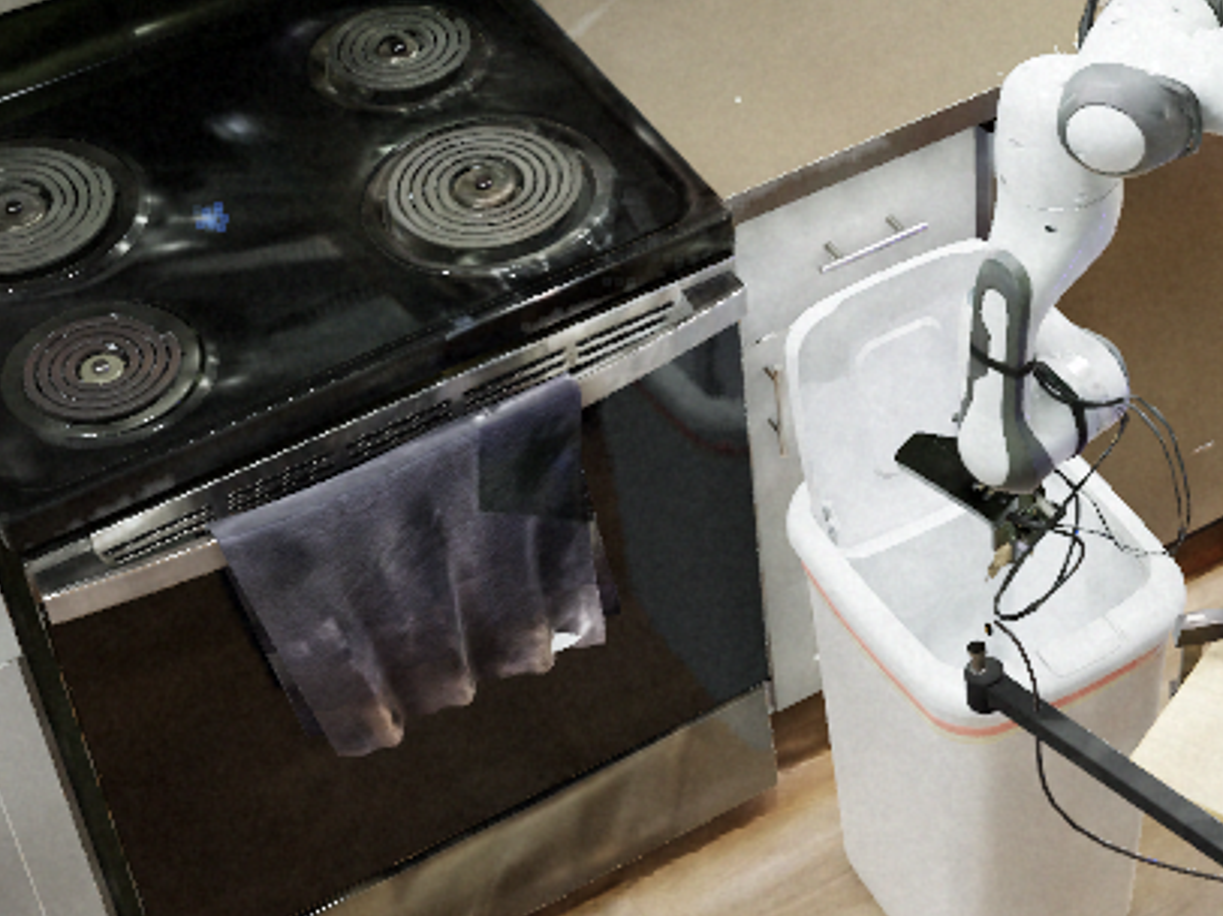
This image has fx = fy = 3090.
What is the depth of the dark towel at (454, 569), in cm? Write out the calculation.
Physical span ≈ 35.2 cm
Endpoints: (265, 650), (593, 511)
Apparent span = √((593 − 265)² + (650 − 511)²) = 356 px
Distance = focal length × physical span / apparent span = 3090 × 35.2 / 356 = 305.5 cm
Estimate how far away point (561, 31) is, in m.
3.224
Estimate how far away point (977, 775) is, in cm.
317.0
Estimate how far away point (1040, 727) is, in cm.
245.4
